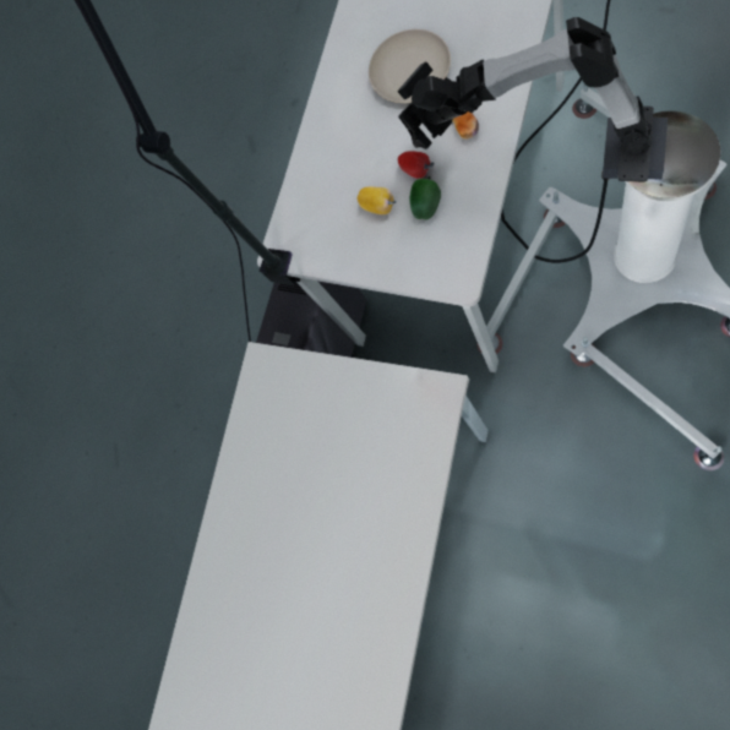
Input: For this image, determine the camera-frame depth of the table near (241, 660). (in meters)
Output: approximately 1.83 meters
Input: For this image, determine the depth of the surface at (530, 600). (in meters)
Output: approximately 2.40 meters
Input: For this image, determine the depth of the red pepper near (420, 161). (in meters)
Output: approximately 1.90 meters
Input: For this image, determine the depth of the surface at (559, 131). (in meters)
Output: approximately 2.77 meters
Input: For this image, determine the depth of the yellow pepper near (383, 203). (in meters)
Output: approximately 1.89 meters
